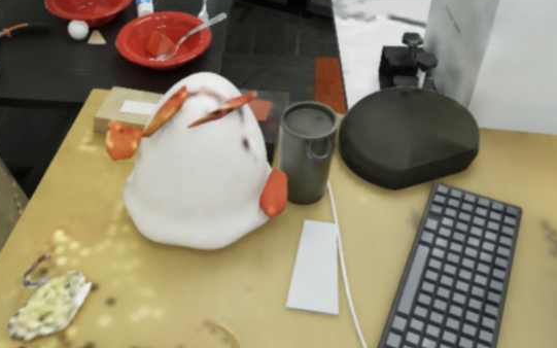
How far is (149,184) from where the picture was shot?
0.771 metres

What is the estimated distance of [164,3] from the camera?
1.319 m

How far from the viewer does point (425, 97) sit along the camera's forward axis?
98.9 centimetres

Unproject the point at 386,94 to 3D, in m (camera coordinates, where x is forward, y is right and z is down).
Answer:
(0.993, 0.174, -0.129)

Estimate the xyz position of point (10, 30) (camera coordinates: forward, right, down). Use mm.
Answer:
(1208, -544, -292)

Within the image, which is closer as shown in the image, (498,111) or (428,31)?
(498,111)

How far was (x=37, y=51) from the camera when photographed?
1.183m

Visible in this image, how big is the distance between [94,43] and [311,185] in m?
0.610

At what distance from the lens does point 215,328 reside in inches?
29.47

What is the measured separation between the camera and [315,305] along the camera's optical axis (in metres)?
0.771

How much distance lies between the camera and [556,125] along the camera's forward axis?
3.537ft

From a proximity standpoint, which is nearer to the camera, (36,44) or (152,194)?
(152,194)

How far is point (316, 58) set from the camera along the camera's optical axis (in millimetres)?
2423

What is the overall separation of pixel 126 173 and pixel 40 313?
254 mm

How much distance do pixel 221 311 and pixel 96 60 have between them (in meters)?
0.630

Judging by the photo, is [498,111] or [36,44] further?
[36,44]

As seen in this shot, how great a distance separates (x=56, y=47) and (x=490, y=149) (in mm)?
835
